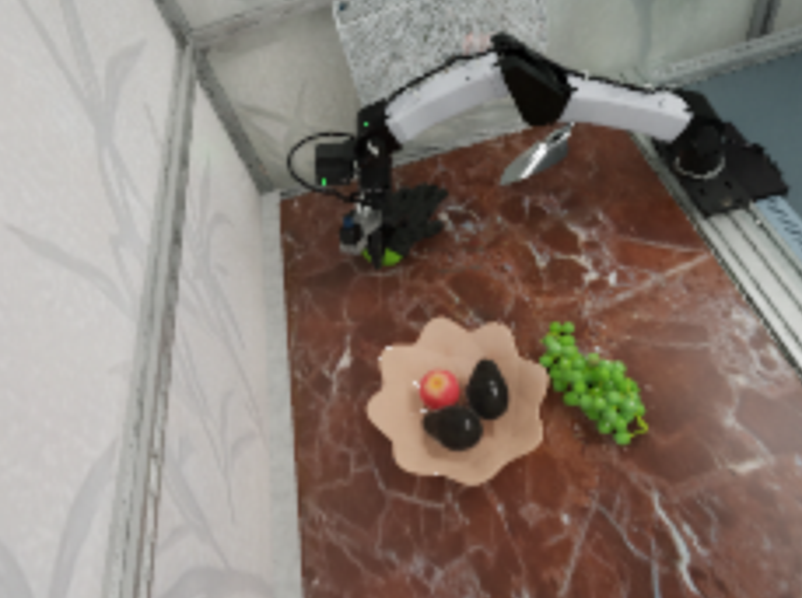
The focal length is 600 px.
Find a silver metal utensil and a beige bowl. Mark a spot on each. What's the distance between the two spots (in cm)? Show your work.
Silver metal utensil: at (516, 169), depth ≈ 112.6 cm
Beige bowl: at (404, 424), depth ≈ 86.9 cm
Offset in the image plane ≈ 47.5 cm
Depth offset = 112.6 - 86.9 = 25.7 cm
Straight-line distance = √(offset in the image plane² + depth offset²) = √(47.5² + 25.7²) = 54.0 cm
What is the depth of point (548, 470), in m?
0.800
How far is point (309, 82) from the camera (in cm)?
117.9
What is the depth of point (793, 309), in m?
0.828
